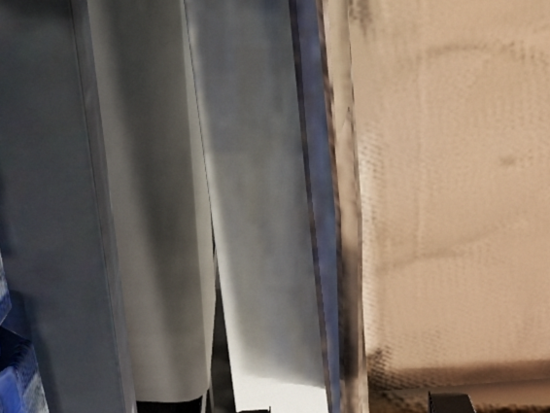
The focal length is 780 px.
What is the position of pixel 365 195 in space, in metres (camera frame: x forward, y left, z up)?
(0.288, -0.034, 0.004)

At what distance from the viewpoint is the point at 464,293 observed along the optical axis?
31.8cm

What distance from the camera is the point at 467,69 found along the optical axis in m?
0.257

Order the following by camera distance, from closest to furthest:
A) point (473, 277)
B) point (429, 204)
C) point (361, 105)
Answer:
point (361, 105) < point (429, 204) < point (473, 277)

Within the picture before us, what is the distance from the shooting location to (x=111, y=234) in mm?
357

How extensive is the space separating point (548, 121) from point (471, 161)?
30 millimetres

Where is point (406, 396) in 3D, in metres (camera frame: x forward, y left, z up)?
(0.350, -0.060, -0.086)

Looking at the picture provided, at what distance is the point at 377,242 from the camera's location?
0.301m

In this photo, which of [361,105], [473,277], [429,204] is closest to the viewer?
[361,105]

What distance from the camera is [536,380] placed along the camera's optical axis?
0.350 meters

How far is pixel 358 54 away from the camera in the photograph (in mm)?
253

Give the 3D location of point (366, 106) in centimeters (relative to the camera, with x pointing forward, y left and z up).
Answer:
(26.5, -3.1, 3.4)

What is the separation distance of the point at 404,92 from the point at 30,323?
0.210 m

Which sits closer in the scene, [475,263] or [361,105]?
[361,105]

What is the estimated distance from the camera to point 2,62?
289 mm

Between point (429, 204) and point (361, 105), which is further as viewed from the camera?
point (429, 204)

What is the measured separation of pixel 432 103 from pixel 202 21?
0.082m

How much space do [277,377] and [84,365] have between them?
9.7cm

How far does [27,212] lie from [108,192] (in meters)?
0.037

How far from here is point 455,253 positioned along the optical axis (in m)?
0.305

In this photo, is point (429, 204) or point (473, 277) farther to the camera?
point (473, 277)

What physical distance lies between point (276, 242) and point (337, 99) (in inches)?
7.26

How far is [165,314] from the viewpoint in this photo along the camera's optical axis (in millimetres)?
800
